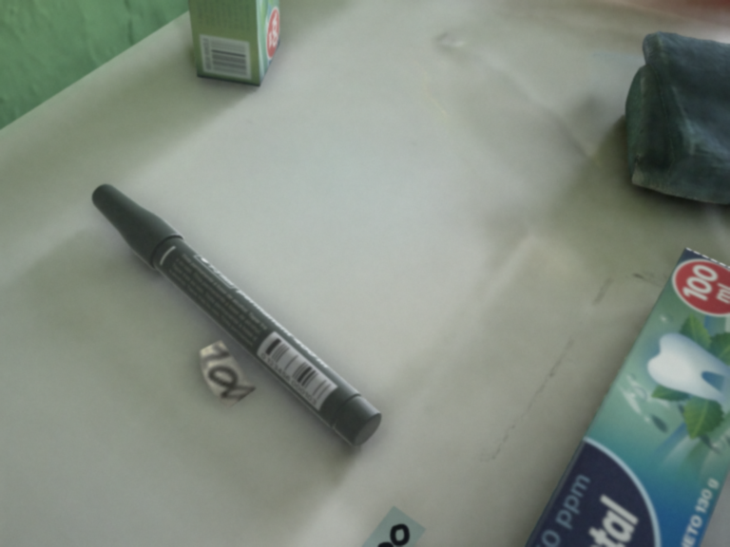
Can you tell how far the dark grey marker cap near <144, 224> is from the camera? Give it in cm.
30.1 cm

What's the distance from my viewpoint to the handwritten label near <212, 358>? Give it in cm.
27.6 cm

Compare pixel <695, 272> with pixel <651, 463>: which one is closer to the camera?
pixel <651, 463>

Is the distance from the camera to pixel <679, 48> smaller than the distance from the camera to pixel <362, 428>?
no

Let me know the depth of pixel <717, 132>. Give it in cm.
33.7 cm

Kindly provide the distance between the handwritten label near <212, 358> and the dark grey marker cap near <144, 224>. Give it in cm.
6.2 cm

